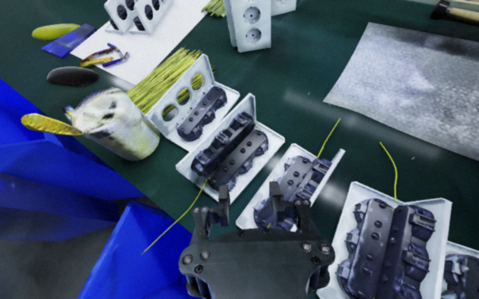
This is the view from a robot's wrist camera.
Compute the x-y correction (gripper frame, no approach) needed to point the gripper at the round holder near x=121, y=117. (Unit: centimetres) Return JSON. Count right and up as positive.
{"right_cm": -20.1, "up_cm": 1.3}

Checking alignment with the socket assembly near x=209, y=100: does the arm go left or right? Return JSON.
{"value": "left"}

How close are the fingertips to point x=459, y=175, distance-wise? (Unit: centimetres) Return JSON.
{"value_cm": 38.3}

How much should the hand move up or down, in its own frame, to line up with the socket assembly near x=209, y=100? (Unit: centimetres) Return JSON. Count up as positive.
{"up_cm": 1.2}

